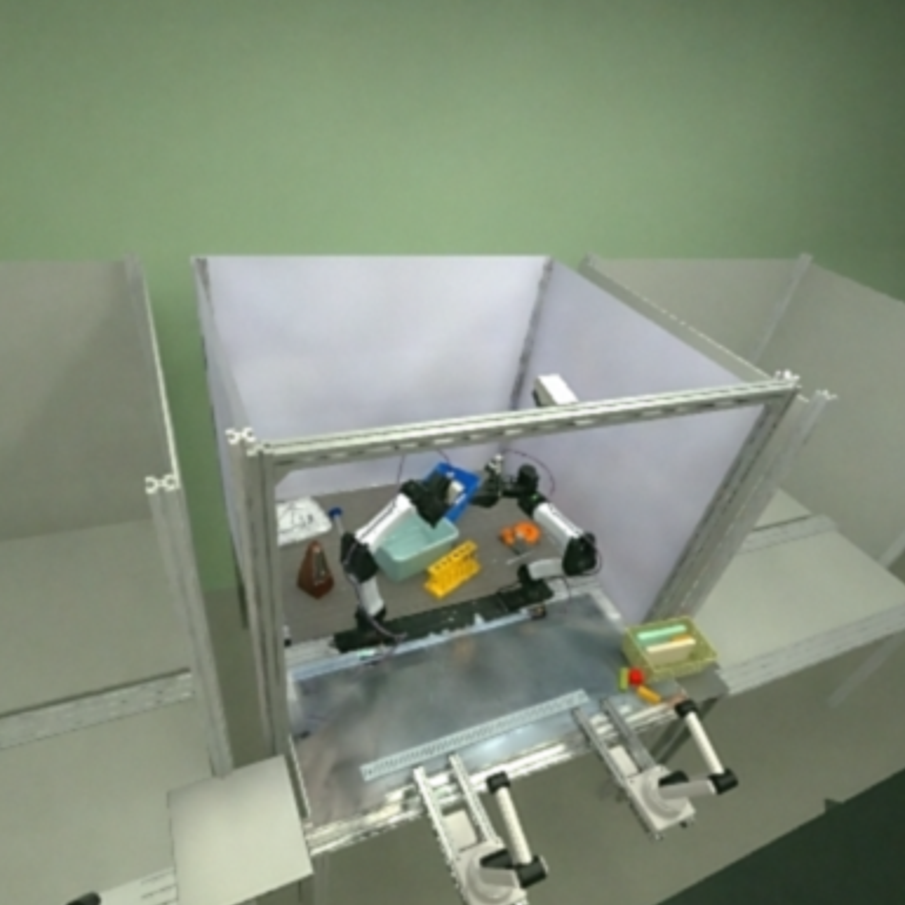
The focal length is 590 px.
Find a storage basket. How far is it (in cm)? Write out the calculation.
Position in the image: (696, 666)
Opposite edges: (627, 658), (707, 640)
Span in the image = √((707 − 627)² + (658 − 640)²) = 82 px
Real span ≈ 27.9 cm
Depth = focal length × real span / span in the image = 590 × 27.9 / 82 = 200.7 cm
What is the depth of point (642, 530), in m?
1.966
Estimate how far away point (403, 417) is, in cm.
237.5
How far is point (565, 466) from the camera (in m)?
2.298
